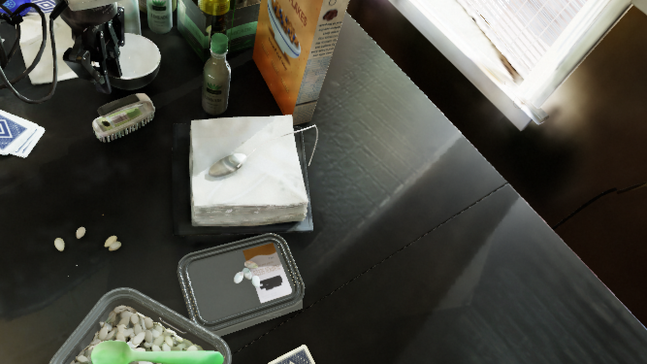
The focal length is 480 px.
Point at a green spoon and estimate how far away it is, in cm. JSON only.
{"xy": [114, 353], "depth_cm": 59.0}
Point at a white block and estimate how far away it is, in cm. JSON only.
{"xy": [266, 177], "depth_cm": 73.6}
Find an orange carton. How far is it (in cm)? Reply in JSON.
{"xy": [287, 10], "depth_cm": 79.8}
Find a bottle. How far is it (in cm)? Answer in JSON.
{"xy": [218, 87], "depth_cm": 83.1}
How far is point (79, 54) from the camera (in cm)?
63.4
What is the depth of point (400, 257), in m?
0.81
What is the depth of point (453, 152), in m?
0.98
